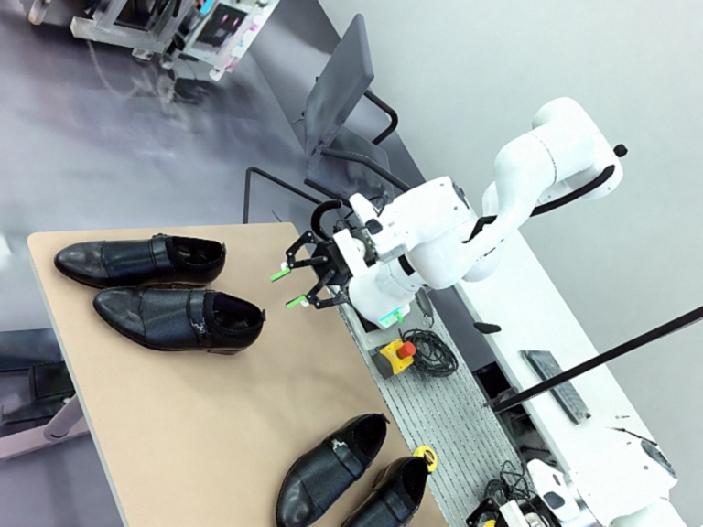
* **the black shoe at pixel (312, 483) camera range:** 0.94 meters.
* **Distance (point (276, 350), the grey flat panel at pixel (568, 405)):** 1.11 meters.
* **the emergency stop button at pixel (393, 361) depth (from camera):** 1.45 meters.
